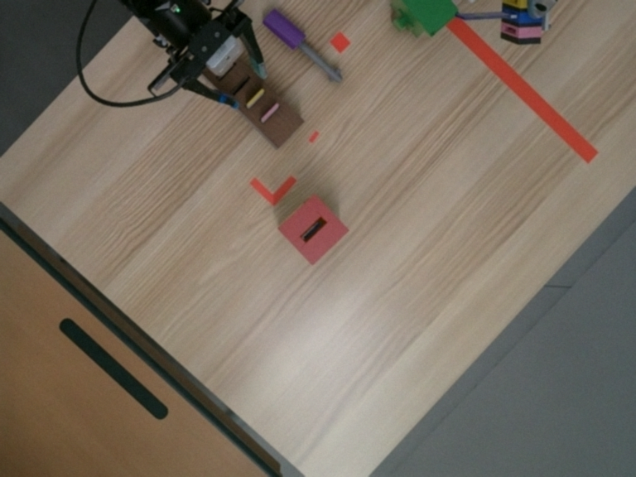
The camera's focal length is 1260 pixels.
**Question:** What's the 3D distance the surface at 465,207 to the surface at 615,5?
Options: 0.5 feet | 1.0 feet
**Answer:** 1.0 feet

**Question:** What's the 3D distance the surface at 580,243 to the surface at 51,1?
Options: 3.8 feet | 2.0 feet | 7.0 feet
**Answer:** 3.8 feet

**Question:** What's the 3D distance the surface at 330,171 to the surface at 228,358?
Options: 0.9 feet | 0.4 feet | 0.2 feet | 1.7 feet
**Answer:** 0.9 feet

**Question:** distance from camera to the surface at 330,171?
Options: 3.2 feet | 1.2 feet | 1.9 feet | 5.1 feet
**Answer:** 5.1 feet

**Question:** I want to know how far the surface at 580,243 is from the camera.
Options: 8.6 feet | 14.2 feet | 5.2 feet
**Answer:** 5.2 feet

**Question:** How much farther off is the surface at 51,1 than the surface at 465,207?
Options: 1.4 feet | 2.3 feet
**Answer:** 2.3 feet

